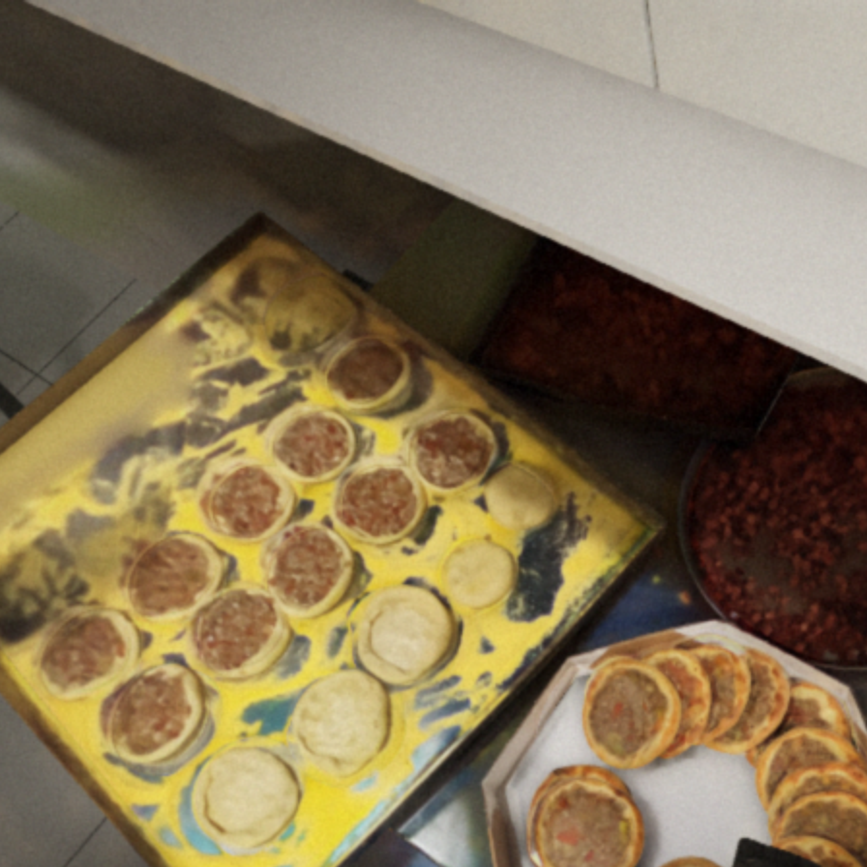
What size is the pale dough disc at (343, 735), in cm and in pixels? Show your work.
True size: about 11.4 cm
Opposite edges: (318, 781), (375, 677)
Size in pixels = sqrt((375 - 318)^2 + (781 - 677)^2) = 119 px
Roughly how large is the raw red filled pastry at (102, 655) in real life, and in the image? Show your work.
True size: about 11.0 cm
Opposite edges: (42, 655), (141, 655)
Size in pixels = 141 - 42 = 99 px
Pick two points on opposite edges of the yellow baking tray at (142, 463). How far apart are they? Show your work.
True size: about 60.3 cm
Opposite edges: (58, 761), (458, 361)
Size in pixels = sqrt((458 - 58)^2 + (761 - 361)^2) = 566 px
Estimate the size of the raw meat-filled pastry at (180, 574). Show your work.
True size: about 10.7 cm
Opposite edges: (140, 615), (212, 543)
Size in pixels = sqrt((212 - 140)^2 + (615 - 543)^2) = 102 px
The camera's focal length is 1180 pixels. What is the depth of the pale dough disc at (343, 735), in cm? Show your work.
Distance = focal length * true size / size in pixels = 1180 * 11.4 / 119 = 113.0 cm
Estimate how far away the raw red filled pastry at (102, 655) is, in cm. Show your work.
Distance = focal length * true size / size in pixels = 1180 * 11.0 / 99 = 131.1 cm
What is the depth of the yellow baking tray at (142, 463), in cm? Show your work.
Distance = focal length * true size / size in pixels = 1180 * 60.3 / 566 = 125.7 cm
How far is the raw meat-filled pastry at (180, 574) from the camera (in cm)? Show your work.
Distance = focal length * true size / size in pixels = 1180 * 10.7 / 102 = 123.8 cm
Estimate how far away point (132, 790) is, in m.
1.18
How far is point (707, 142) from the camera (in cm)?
95.8
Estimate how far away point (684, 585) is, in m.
1.22
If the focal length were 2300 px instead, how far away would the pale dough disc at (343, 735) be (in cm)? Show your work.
Distance = focal length * true size / size in pixels = 2300 * 11.4 / 119 = 220.3 cm
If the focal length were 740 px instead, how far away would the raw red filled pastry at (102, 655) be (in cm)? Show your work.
Distance = focal length * true size / size in pixels = 740 * 11.0 / 99 = 82.2 cm
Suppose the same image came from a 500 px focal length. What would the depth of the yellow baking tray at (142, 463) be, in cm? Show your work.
Distance = focal length * true size / size in pixels = 500 * 60.3 / 566 = 53.3 cm
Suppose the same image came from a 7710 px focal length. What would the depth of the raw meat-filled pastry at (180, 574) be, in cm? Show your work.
Distance = focal length * true size / size in pixels = 7710 * 10.7 / 102 = 808.8 cm
